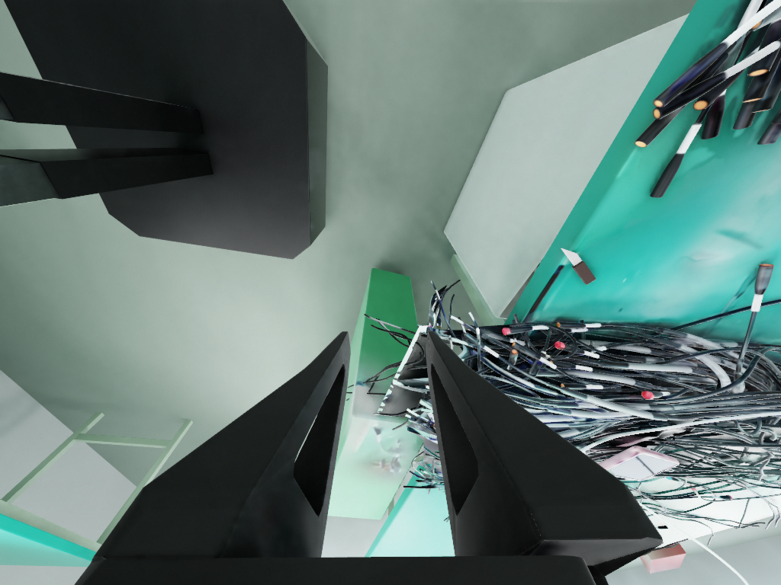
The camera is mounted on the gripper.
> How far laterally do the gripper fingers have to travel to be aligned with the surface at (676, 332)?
Right 35.8 centimetres.
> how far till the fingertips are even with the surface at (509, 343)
13.9 centimetres.
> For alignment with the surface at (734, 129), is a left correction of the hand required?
No.
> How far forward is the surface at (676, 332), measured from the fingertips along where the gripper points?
12.7 centimetres.
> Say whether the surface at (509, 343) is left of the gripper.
No.
